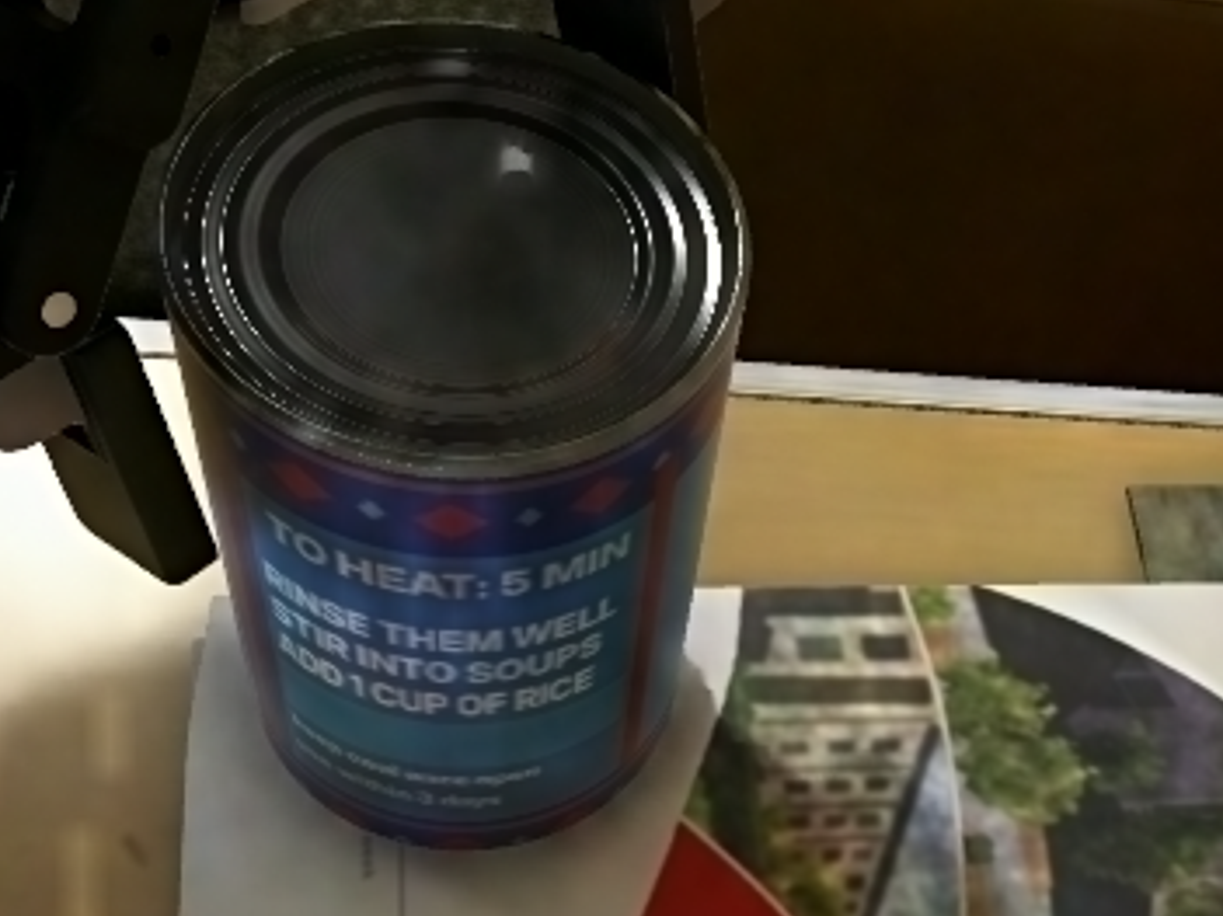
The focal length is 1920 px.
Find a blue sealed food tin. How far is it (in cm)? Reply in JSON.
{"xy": [489, 565], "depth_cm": 24.6}
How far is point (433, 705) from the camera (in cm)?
27.7
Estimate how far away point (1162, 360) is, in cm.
58.8
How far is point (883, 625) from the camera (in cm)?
35.8
